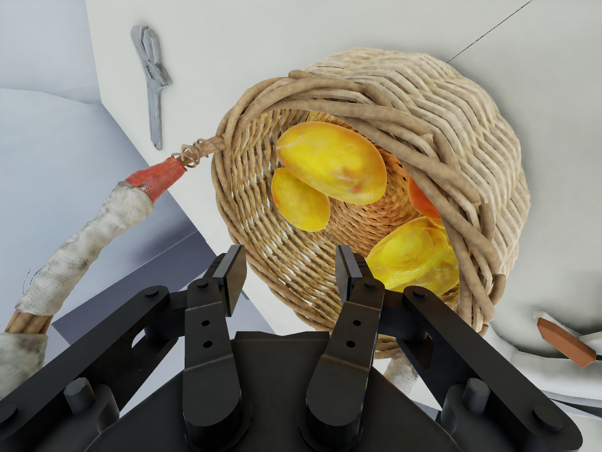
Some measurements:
distance from the surface at (116,163) to the surface at (353,186) ... 0.639 m
Euclidean the surface at (446,109)–the silver adjustable wrench at (140,34) ... 0.399 m
the silver adjustable wrench at (140,34) distance from viewpoint ... 0.334 m
camera-to-mango at (346,161) distance ... 0.180 m
distance camera to the surface at (543,199) ... 0.162 m
camera depth of the surface at (52,237) ... 0.519 m
the surface at (28,174) depth from viewpoint ... 0.514 m
the surface at (19,163) distance to camera ... 0.507 m
